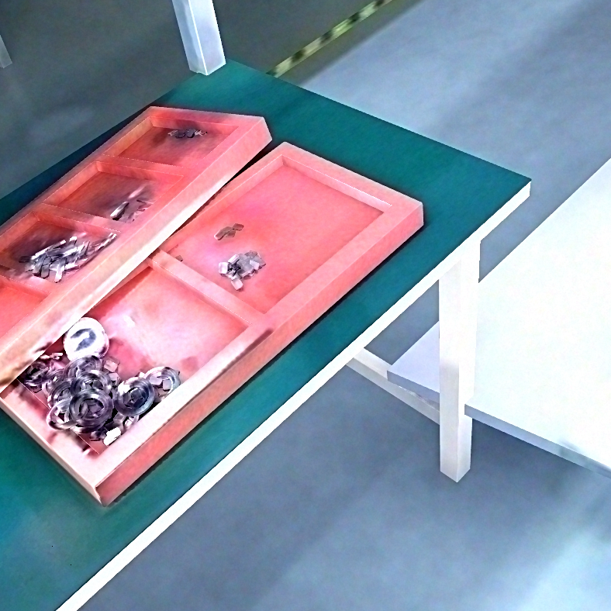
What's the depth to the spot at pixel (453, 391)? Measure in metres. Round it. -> That's 1.3 meters.
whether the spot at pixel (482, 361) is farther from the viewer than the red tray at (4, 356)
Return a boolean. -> True
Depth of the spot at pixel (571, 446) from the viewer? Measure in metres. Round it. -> Roughly 1.3 meters.
